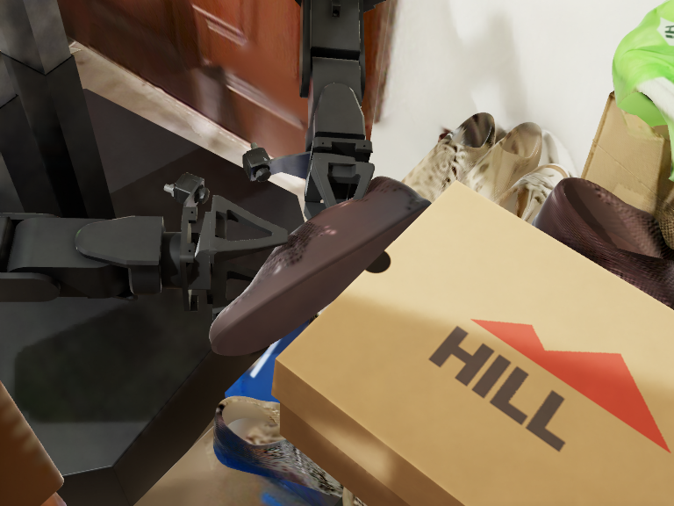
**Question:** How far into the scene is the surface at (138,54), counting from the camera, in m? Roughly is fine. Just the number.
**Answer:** 1.8

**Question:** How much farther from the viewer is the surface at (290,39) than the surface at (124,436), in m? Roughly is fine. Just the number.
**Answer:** 0.4

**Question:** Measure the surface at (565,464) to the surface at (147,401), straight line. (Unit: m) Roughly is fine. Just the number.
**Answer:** 0.7

